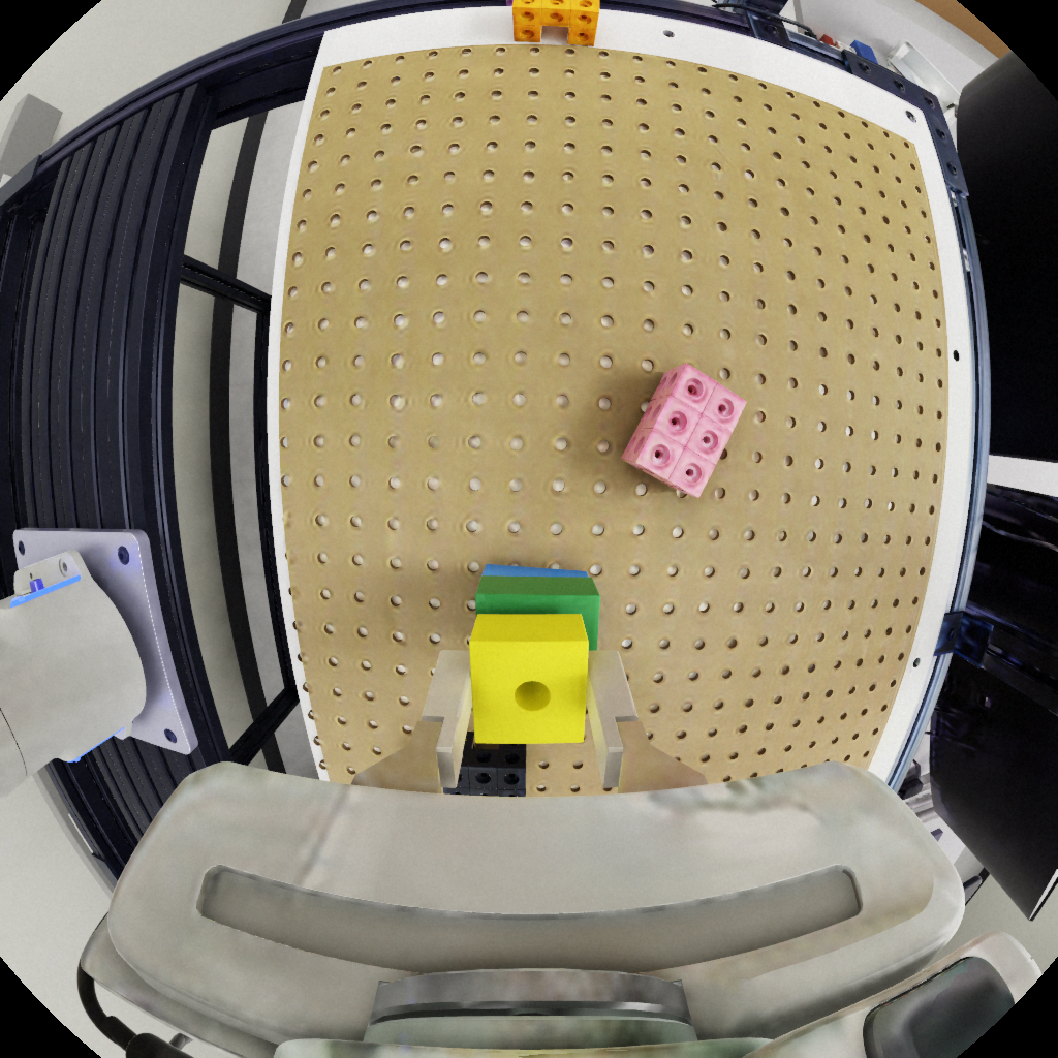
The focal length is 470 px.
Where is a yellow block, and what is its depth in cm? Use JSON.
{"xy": [551, 688], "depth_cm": 18.9}
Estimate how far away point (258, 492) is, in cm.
112.3
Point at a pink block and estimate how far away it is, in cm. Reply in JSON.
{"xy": [704, 408], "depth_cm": 22.9}
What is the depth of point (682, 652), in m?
0.299
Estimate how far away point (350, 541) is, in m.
0.286
